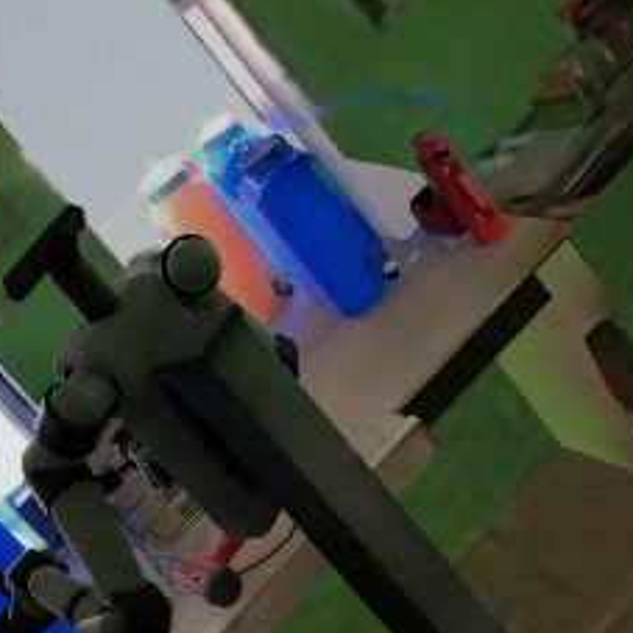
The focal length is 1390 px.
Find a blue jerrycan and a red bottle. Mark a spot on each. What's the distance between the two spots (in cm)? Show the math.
Blue jerrycan: pixel (305, 232), depth ≈ 290.3 cm
Red bottle: pixel (439, 160), depth ≈ 279.1 cm
Difference in the image plane ≈ 29.9 cm
Depth difference = 290.3 - 279.1 = 11.2 cm
Distance = sqrt(difference in the image plane^2 + depth difference^2) = sqrt(29.9^2 + 11.2^2) = 31.9 cm
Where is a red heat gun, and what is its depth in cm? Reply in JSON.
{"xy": [202, 578], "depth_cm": 243.1}
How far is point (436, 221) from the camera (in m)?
3.02
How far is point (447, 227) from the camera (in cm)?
300.1
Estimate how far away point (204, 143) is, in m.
3.20
